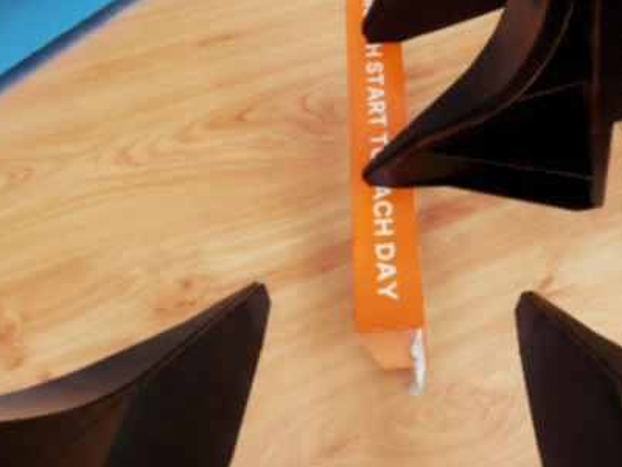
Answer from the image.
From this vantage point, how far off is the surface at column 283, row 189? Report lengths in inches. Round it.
Depth: 12 in.
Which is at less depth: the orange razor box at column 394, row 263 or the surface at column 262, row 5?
The orange razor box at column 394, row 263, I think.
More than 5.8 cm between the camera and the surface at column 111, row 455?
yes
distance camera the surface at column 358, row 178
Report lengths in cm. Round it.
Estimated at 19 cm.
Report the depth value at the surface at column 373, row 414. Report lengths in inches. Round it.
The depth is 10 in.
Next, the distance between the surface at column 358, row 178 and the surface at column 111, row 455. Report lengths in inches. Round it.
~5 in
